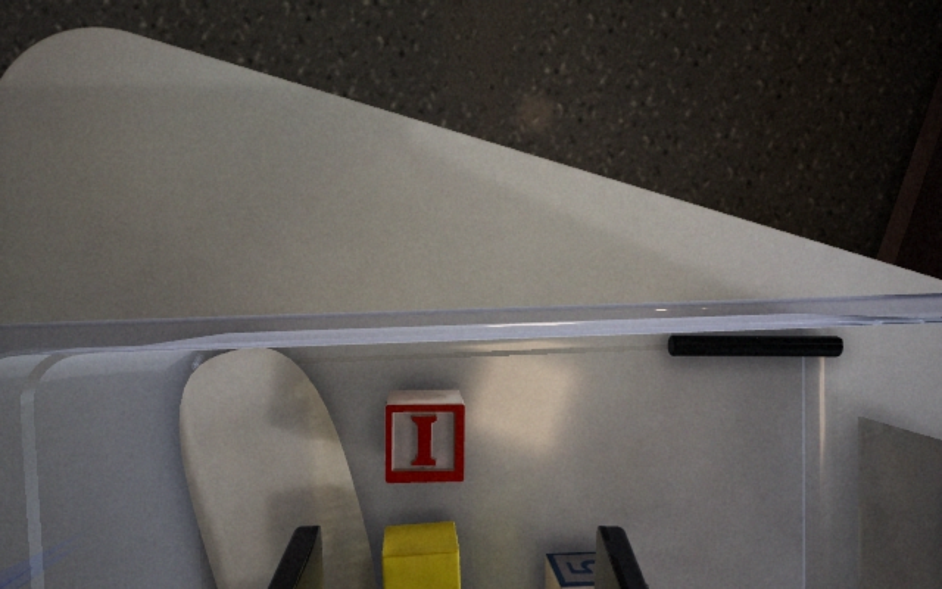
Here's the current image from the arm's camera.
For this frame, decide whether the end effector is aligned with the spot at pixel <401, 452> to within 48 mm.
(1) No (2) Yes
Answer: (2)
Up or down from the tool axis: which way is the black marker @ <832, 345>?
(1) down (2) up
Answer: (2)
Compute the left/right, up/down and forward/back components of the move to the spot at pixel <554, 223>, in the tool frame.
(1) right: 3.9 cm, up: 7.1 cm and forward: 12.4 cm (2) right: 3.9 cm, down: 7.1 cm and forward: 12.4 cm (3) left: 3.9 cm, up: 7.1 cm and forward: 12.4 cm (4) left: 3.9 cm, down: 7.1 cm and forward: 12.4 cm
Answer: (1)
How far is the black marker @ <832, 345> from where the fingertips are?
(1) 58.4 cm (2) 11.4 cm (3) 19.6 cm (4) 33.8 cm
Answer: (3)
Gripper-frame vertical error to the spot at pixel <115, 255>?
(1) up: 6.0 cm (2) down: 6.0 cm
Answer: (1)
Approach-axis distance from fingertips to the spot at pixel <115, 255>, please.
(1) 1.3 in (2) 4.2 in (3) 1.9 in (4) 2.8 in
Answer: (2)
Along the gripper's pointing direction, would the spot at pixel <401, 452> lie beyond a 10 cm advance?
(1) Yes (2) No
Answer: (2)
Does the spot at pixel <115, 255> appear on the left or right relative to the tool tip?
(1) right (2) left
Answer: (2)
